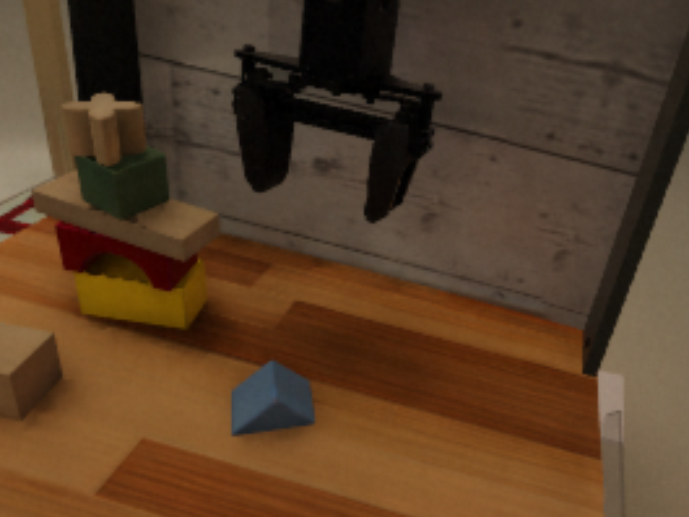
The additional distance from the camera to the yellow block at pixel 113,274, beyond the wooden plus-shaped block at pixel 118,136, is 2.0 in.
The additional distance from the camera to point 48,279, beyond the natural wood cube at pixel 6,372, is 4.0 in.
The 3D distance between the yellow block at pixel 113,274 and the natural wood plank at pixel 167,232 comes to 2.4 in.
